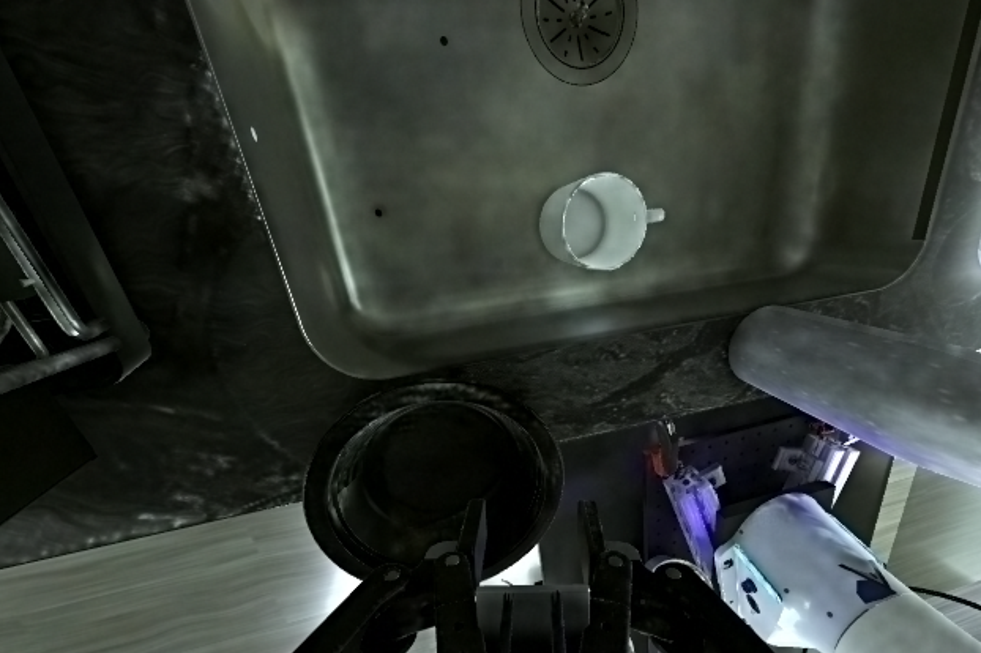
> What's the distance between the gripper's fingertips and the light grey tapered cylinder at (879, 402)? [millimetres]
Around 204 mm.
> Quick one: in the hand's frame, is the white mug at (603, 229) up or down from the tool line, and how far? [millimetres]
Up by 157 mm.
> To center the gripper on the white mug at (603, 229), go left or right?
Right.
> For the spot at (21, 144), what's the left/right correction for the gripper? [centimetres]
Left by 22.6 cm.
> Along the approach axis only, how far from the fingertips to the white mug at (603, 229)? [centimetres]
Around 27.9 cm.
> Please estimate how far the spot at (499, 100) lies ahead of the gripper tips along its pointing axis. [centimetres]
Around 25.0 cm.
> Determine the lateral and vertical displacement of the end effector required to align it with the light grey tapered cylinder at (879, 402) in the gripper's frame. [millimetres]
Right by 194 mm and up by 40 mm.
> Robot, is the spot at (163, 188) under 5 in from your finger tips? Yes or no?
No.
